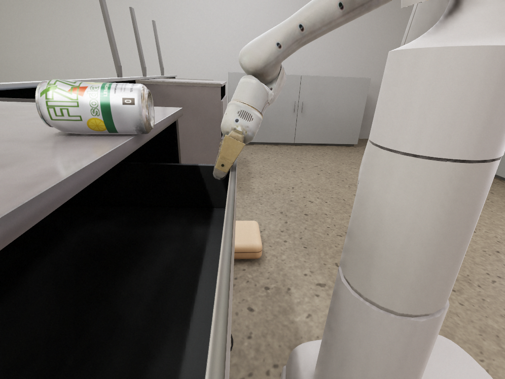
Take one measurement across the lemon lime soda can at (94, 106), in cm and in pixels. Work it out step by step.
Actual span ~ 6.2 cm
Edges: (93, 134), (96, 82)
Apparent span = sqrt((96 - 93)**2 + (134 - 82)**2) = 52 px
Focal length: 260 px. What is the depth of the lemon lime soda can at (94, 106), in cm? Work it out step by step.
Depth = focal length * actual span / apparent span = 260 * 6.2 / 52 = 31.0 cm
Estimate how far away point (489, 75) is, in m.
0.233
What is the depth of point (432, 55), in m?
0.248
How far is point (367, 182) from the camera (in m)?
0.341
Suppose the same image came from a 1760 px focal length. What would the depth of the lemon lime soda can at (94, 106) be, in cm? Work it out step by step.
Depth = focal length * actual span / apparent span = 1760 * 6.2 / 52 = 209.8 cm
